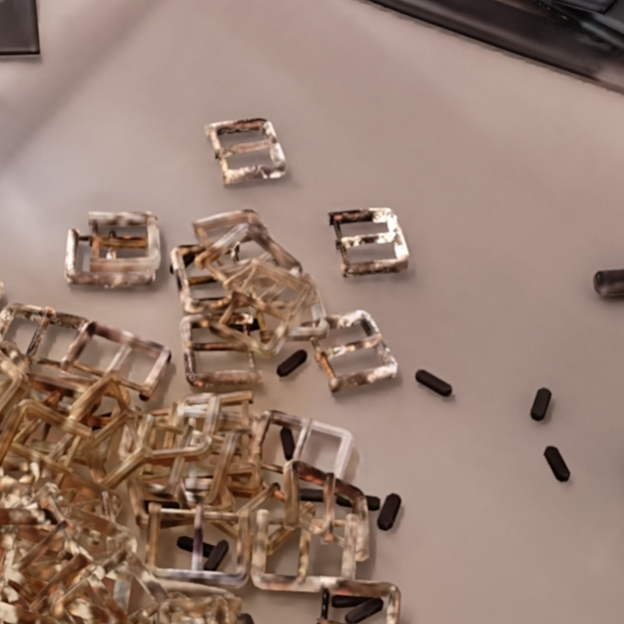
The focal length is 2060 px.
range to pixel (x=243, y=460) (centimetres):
49.1
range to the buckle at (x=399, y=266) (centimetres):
54.7
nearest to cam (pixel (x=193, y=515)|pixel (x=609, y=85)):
pixel (x=193, y=515)
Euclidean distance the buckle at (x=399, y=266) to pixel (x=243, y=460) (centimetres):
8.3
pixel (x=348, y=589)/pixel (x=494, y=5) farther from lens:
pixel (x=494, y=5)
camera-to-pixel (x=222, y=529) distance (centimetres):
48.1
